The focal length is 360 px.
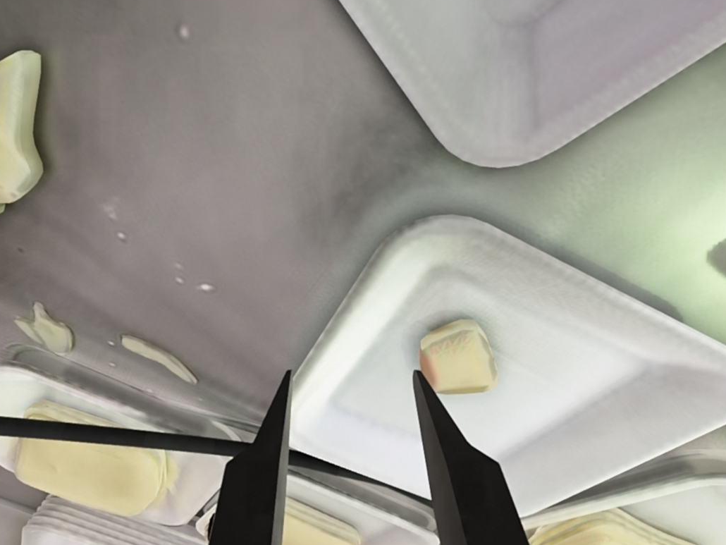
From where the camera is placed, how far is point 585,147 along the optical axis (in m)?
0.115

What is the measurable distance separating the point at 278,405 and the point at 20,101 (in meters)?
0.126

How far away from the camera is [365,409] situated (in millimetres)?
188

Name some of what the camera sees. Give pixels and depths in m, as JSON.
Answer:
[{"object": "square cheese scrap", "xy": [451, 363], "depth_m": 0.153}, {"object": "black power cord", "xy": [89, 436], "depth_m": 0.161}]

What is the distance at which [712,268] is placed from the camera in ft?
0.449

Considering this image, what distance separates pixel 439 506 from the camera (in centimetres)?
9.1

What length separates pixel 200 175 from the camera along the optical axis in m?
0.124

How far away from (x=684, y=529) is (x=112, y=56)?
1.202ft

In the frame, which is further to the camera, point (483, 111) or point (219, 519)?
point (483, 111)

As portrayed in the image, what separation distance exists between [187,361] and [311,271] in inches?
3.66

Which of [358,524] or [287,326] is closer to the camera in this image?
[287,326]

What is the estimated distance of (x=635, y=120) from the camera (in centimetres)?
11.1

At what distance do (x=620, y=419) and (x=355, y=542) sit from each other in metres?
0.202

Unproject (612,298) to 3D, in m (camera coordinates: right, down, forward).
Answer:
(0.078, 0.008, 0.122)

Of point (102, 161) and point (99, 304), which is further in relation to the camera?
point (99, 304)

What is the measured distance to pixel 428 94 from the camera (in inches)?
3.41

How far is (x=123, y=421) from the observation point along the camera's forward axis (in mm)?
211

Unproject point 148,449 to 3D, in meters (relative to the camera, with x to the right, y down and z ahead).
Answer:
(-0.137, 0.112, 0.214)
